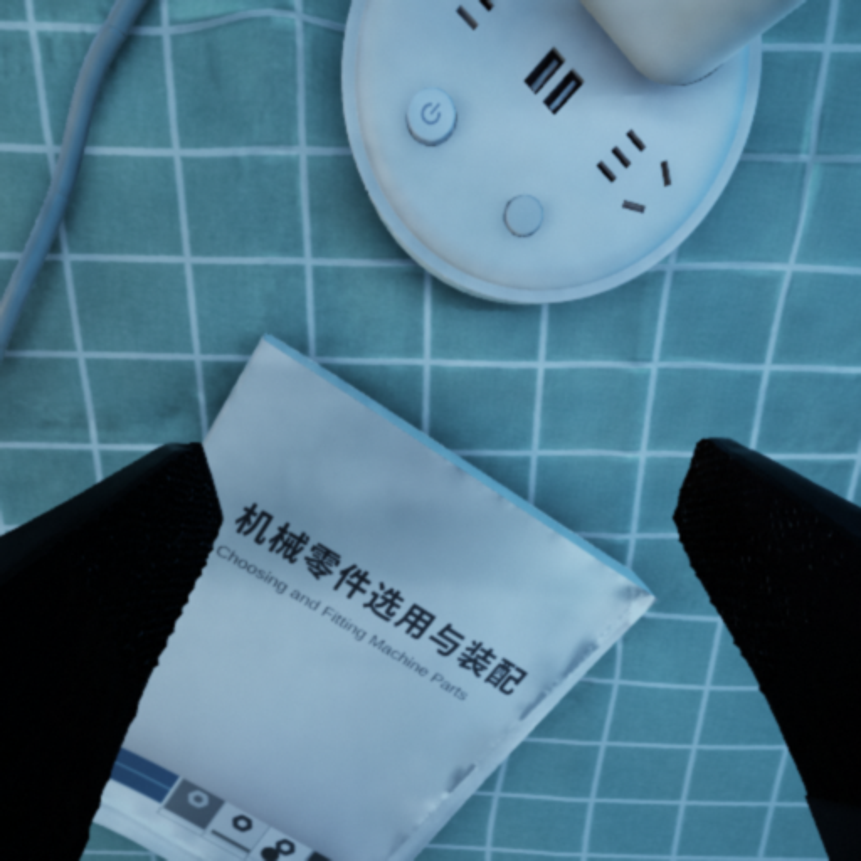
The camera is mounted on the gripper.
Query: Say the move that gets the fingers lined up with the power cord at x=113, y=41. Give it in millimetres. Answer in JSON. Use signs: + is left and down.
Result: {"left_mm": 113, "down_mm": -88}
Query: What translation, sideways and vertical only, points the jaws at pixel x=143, y=194? Give it in millimetres. Answer in JSON. Positive means left and down.
Result: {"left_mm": 114, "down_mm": -40}
Query: Is the gripper going to be short of the power cord at x=113, y=41 even after moving 58 mm in the direction it points? Answer in JSON.
Result: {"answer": true}
Query: By how much, and which way, is pixel x=688, y=315 off to the side of the gripper? Give it in millimetres. Answer in JSON. Use signs: + is left.
Result: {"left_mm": -100}
Query: Could you tell me how far to the left or right pixel x=533, y=581 is from the fingers? Give it in millimetres. Answer in JSON. Count left as positive.
Result: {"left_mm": -39}
Query: In the direction the gripper is pointing, how far off is pixel x=533, y=581? Give it in millimetres. Answer in JSON.
Result: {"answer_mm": 60}
